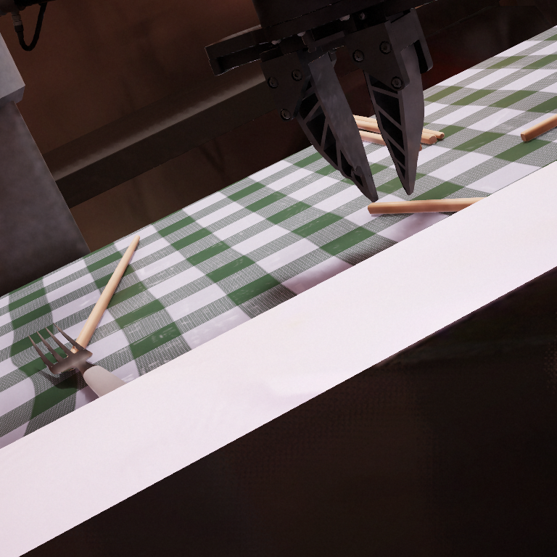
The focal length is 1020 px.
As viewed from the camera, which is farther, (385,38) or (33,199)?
(33,199)

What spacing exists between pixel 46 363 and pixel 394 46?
26.3 cm

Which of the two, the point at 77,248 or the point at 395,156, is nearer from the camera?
the point at 395,156

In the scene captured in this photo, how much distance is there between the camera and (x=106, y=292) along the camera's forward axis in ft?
2.208

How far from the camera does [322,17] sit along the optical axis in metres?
0.472

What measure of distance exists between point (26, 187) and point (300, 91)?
399mm

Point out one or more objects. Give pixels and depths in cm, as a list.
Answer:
- fork (91, 376): 51.0 cm
- wooden chopstick (112, 285): 68.8 cm

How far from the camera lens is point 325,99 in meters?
0.516

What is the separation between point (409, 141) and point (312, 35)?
72 mm

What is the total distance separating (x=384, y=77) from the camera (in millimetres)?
484

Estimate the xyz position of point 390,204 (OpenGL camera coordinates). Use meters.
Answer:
(0.065, 0.043, -0.590)

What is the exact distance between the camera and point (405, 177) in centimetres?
51.6

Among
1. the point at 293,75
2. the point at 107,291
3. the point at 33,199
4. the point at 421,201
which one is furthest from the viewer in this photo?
the point at 33,199

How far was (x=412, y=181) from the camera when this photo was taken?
52.1 centimetres

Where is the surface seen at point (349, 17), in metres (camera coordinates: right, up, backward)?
(0.033, 0.122, -0.476)

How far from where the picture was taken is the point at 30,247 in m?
0.853

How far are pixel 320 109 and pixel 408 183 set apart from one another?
0.197 feet

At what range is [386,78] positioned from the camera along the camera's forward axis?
484 mm
